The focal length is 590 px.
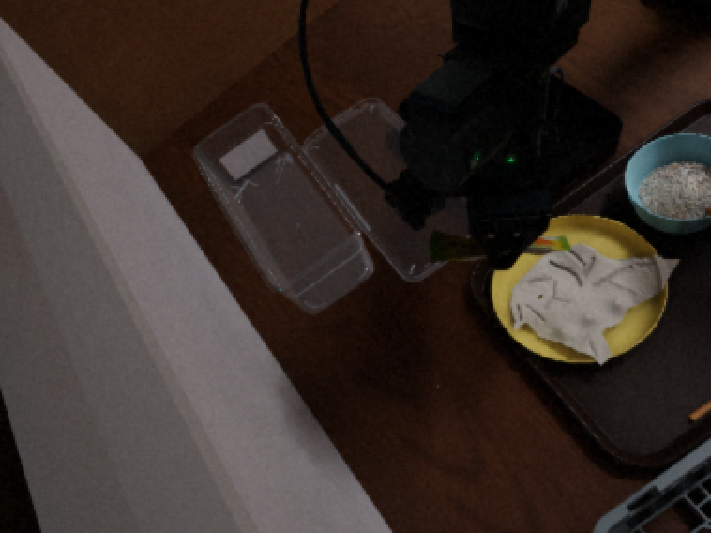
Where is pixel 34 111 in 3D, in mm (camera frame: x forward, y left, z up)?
(592, 316, 152)

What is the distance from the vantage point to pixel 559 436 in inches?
24.03

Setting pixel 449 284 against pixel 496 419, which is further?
pixel 449 284

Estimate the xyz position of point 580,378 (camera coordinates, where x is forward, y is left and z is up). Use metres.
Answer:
(0.627, -0.241, -0.120)

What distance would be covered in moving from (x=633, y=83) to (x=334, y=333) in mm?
523

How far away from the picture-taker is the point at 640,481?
0.57 metres

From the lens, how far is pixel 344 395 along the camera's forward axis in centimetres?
71.6

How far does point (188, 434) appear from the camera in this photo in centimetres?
33.8

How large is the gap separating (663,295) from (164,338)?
50.5 centimetres

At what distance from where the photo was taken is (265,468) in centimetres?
40.3

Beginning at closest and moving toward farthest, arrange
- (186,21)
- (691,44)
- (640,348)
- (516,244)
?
(516,244)
(640,348)
(691,44)
(186,21)

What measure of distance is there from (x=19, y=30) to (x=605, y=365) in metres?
0.90

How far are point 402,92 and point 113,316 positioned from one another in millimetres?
659

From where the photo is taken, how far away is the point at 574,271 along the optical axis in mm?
680

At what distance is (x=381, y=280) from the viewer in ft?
2.55

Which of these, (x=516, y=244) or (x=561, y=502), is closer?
(x=516, y=244)

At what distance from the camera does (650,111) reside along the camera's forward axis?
76.6cm
